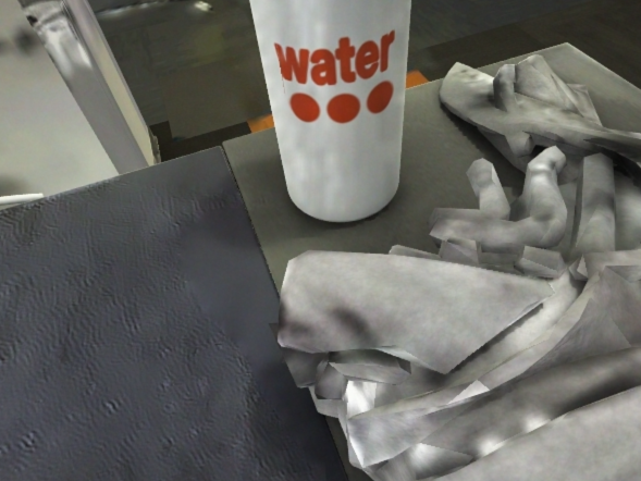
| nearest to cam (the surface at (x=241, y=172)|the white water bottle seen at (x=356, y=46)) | white water bottle seen at (x=356, y=46) |
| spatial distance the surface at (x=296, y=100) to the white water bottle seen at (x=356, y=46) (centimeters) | 5 |
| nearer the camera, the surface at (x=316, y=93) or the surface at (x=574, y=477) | surface at (x=574, y=477) |
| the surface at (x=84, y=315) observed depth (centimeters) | 31 |
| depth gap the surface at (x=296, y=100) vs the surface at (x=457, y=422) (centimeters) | 10 |
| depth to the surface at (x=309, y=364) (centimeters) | 20 |
